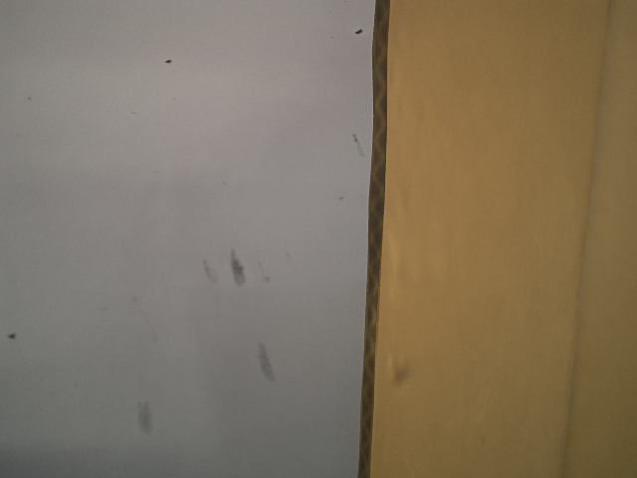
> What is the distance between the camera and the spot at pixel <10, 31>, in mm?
290 millimeters
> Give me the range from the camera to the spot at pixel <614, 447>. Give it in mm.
107 millimeters
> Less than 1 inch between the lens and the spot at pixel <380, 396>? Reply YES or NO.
NO
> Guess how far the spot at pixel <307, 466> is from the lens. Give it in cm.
19 centimeters
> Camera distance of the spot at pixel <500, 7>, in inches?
3 inches
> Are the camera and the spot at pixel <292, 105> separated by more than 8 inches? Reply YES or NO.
YES
